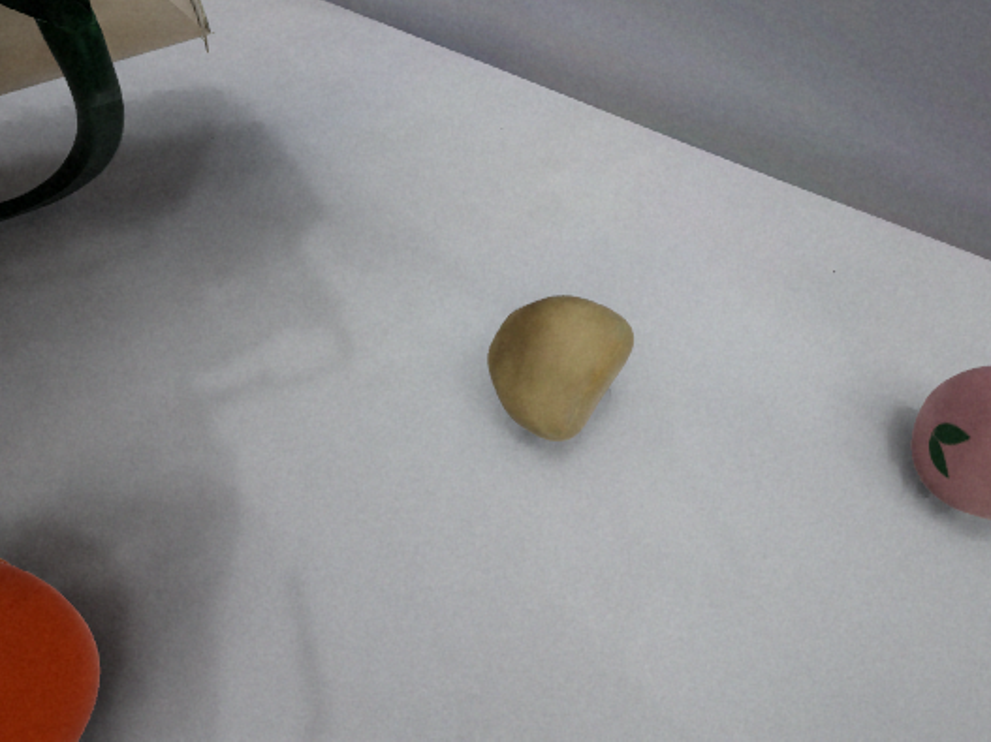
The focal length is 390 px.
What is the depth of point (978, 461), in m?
0.155
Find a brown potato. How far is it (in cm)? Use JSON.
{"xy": [527, 361], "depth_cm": 14.2}
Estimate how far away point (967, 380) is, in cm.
16.9
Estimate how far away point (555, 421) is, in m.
0.143
